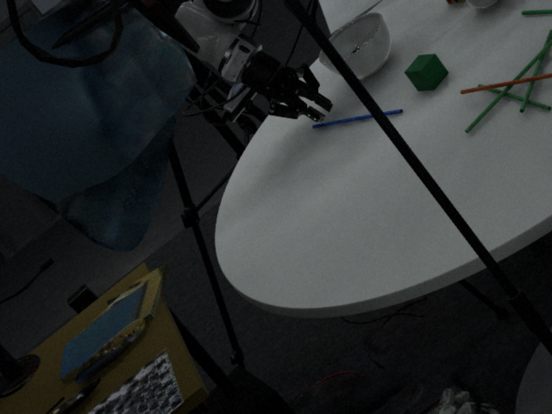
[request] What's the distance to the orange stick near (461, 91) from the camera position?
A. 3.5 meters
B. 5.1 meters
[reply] A
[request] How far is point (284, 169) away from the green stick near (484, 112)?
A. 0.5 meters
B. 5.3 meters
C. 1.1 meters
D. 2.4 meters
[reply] A
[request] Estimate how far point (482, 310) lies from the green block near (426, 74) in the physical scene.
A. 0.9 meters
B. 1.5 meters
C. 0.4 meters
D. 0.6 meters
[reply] A
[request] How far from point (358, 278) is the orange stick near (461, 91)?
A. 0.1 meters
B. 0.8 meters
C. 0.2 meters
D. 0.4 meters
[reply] D
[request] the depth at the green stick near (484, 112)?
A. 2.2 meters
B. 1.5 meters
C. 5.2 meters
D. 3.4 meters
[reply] D
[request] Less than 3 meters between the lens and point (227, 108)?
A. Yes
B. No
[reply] B
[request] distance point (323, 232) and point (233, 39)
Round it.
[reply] 0.5 meters
